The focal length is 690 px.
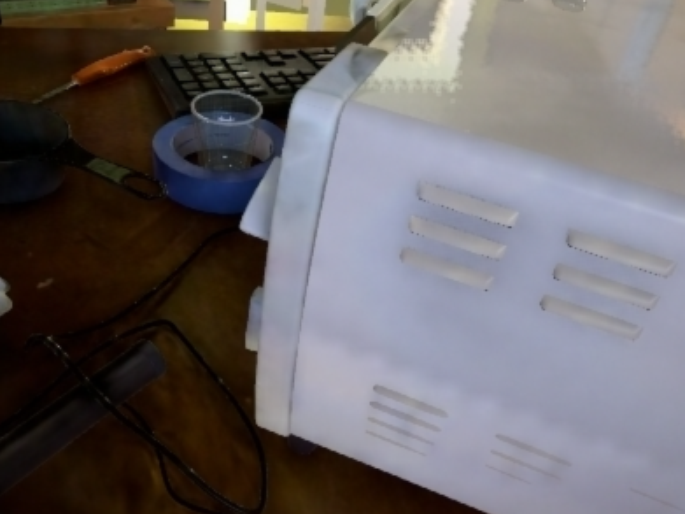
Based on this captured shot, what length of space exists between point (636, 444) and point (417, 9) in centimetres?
21.0

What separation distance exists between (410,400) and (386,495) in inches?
3.42

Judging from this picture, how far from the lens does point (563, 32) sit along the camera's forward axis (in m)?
0.32

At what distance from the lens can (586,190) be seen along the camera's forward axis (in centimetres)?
21.9

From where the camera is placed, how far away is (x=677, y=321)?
0.23 m

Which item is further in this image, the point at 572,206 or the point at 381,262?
the point at 381,262

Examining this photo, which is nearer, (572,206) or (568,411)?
(572,206)

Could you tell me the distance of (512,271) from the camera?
0.24m

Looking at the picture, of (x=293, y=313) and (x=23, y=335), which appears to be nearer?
(x=293, y=313)

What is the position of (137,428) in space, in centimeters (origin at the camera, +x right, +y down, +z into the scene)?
(-8.7, 7.2, 29.6)

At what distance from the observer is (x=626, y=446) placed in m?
0.26

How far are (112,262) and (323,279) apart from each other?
0.23m

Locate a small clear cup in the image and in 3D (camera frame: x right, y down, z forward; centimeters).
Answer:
[225, 135], at (-8.5, -8.8, 49.8)

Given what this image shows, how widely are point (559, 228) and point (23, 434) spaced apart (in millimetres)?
229

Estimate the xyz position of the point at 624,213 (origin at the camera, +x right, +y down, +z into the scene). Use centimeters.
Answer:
(9.0, -1.4, 21.8)

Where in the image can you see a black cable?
[263, 465]

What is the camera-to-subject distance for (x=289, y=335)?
0.29m

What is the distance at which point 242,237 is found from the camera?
49.2 centimetres

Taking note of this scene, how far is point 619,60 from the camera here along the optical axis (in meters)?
0.30
